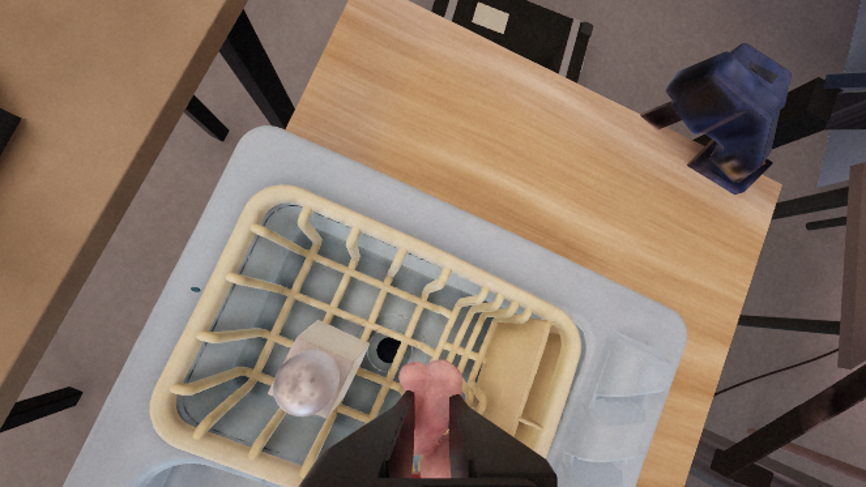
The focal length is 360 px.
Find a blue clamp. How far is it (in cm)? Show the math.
Pixel: (733, 116)
Edge pixels: (682, 69), (771, 147)
Span in the image = √((771 - 682)² + (147 - 69)²) = 118 px
Physical span ≈ 8.3 cm
Distance from the camera = focal length × physical span / span in the image = 360 × 8.3 / 118 = 25.3 cm
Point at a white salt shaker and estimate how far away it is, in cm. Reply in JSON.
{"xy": [315, 366], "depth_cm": 15.0}
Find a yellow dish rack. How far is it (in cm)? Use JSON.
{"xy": [533, 375], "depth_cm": 18.7}
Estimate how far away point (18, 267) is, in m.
0.263
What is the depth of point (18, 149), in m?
0.267
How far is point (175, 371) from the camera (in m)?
0.163
